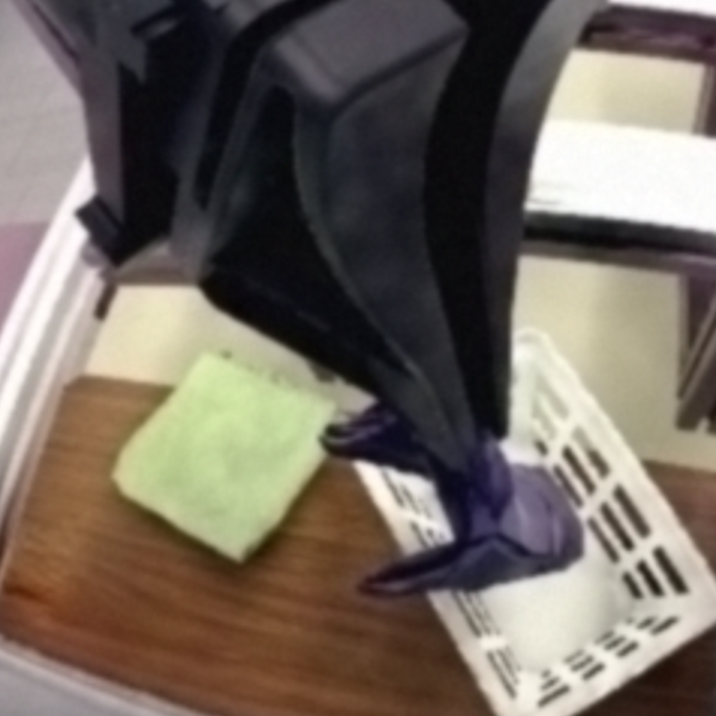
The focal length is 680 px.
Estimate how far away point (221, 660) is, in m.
0.334
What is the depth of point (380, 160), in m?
0.078
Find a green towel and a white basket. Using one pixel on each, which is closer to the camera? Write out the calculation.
Green towel: at (245, 452), depth ~ 36.3 cm
White basket: at (567, 618), depth ~ 29.6 cm
Depths: 29.6 < 36.3
Closer to the camera: white basket
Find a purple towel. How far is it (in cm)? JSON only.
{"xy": [482, 515], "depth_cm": 16.9}
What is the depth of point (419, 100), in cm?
7.1
